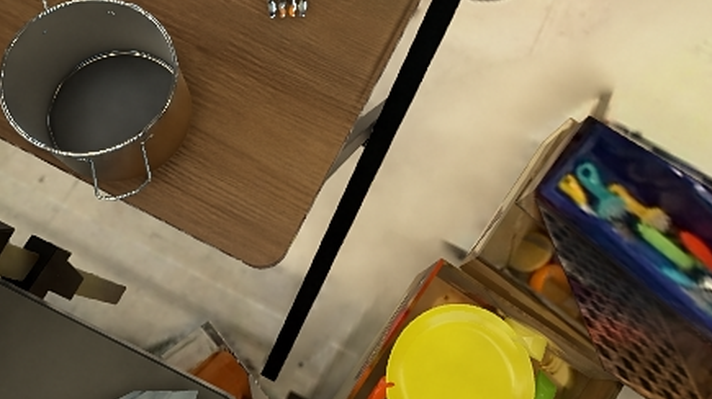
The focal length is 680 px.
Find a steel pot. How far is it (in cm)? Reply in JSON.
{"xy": [126, 123], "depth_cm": 42.7}
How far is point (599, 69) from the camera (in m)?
1.247
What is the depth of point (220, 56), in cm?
44.8
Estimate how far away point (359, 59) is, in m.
0.458
